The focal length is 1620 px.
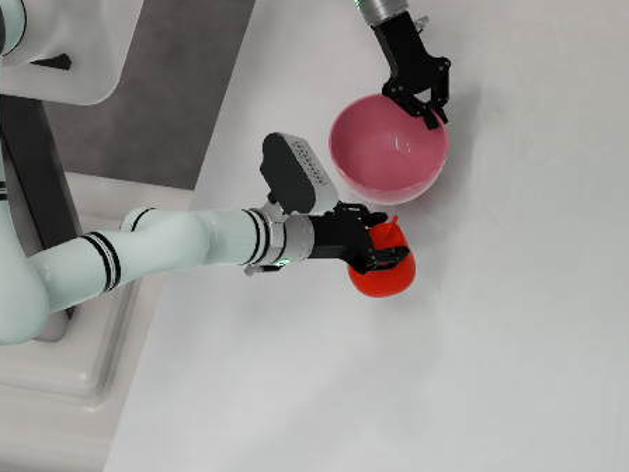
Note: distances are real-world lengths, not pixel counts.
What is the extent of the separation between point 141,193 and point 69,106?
543 millimetres

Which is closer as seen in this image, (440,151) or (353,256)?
(353,256)

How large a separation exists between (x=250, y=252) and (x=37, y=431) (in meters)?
0.830

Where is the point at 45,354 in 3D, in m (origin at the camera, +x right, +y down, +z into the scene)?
(-0.394, 0.174, 2.382)

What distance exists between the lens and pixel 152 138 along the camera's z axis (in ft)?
9.843

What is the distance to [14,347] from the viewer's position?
7.841 feet

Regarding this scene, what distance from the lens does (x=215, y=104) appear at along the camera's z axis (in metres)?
3.033

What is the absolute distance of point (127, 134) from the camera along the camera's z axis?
9.865 feet

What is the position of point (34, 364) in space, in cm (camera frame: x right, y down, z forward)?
(-41.0, 18.8, 237.5)

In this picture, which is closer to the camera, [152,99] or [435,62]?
[435,62]

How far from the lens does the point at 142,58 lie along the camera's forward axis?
3.093m

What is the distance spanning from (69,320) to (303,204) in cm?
87.1

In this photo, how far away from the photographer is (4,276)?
4.650 ft

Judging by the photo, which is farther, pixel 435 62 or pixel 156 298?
pixel 156 298

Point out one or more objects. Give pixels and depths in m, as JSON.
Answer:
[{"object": "pink bowl", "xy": [375, 166], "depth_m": 2.028}]

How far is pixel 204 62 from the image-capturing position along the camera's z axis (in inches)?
121.35

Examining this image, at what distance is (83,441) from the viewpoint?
7.726 ft

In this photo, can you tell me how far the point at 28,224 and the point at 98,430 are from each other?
376 millimetres
